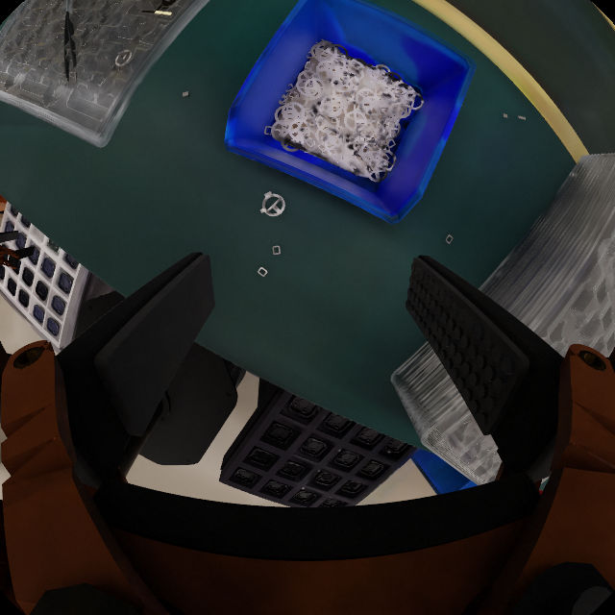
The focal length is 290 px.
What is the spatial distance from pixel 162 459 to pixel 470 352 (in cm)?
93.9

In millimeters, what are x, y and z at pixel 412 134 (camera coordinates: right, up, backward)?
(74, 122, -168)

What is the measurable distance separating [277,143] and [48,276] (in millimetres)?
760

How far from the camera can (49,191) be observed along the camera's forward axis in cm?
18.0

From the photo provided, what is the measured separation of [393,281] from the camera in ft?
0.724

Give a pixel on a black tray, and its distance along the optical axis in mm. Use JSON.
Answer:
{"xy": [263, 414], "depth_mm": 539}

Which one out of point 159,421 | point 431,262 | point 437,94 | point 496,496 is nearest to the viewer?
point 496,496

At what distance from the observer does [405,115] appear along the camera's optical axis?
0.567 feet

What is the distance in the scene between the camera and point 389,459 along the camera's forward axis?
56.8 centimetres

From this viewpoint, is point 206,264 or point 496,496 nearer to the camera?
point 496,496

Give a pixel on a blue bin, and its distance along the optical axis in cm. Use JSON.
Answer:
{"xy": [424, 136], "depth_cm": 15.0}

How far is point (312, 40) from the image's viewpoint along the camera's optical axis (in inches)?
5.76

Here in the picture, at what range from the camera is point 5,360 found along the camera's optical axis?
0.032 m

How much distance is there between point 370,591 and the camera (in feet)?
0.044

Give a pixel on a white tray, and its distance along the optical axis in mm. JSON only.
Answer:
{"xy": [32, 238], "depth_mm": 507}

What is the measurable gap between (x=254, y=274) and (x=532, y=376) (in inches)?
7.77

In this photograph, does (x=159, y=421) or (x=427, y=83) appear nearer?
(x=427, y=83)

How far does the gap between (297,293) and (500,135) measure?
230 millimetres

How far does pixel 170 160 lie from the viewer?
184 mm

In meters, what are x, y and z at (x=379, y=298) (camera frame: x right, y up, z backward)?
(0.057, 0.007, -0.225)
